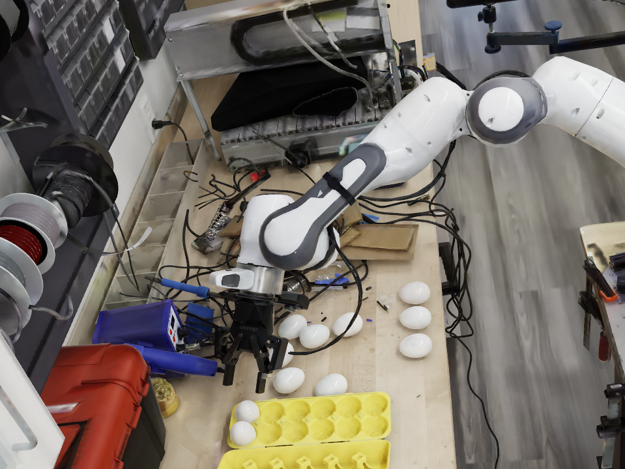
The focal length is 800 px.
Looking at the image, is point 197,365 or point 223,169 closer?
point 197,365

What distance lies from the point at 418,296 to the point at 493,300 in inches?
54.72

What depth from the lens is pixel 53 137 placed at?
1.509 meters

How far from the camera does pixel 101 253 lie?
151.1 centimetres

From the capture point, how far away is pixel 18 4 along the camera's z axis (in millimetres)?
1300

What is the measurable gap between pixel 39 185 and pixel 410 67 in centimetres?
104.3

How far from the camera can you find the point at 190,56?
2190mm

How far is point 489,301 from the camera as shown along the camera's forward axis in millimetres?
2926

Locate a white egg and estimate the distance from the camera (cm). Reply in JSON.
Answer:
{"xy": [287, 376], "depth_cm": 150.0}

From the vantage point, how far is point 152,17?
2.219m

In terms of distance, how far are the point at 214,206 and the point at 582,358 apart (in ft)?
4.474

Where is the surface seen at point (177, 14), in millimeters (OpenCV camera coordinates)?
(-372, -609, 2199)

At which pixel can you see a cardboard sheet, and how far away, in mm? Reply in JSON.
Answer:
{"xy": [388, 241], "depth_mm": 1772}

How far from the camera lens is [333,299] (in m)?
1.708

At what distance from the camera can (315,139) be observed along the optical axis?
209.7 centimetres

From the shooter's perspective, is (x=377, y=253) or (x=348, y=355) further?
(x=377, y=253)

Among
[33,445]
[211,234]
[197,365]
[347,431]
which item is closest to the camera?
[33,445]

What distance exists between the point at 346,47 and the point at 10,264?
46.32 inches

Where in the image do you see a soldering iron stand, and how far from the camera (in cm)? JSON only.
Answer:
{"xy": [212, 241], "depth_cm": 193.9}

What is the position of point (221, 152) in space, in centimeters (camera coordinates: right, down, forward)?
(-26.1, -23.6, 229.5)
